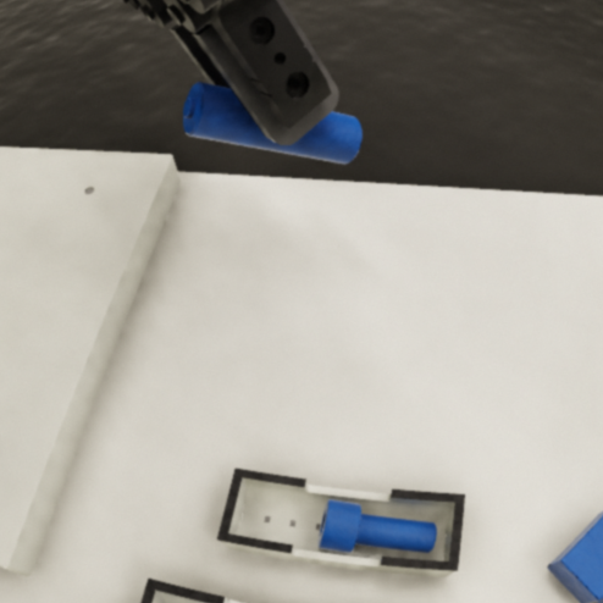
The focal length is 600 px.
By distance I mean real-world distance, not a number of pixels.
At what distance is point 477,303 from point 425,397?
3.6 centimetres

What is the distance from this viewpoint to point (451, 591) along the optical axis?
0.135 metres

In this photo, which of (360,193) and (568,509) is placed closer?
(568,509)

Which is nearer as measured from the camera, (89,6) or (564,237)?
(564,237)

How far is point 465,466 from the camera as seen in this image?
0.502 feet

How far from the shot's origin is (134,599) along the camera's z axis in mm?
139

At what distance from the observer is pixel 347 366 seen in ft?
0.566

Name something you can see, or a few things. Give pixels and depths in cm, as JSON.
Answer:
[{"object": "blue stepped cylinder", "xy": [399, 535], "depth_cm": 13.5}]

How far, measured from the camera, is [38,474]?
144 mm

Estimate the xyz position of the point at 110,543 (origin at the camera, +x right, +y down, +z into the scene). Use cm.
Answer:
(-4.9, 6.7, 14.7)

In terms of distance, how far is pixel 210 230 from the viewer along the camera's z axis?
20.5 cm

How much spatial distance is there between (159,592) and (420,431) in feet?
0.258

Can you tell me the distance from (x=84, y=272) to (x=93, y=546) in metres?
0.084

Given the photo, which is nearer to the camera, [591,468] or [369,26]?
[591,468]

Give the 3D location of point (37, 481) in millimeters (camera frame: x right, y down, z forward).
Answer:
(-67, 50, 143)

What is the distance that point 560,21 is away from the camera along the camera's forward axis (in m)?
0.272

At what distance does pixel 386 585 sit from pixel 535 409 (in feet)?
0.204

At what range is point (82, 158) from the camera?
211 millimetres
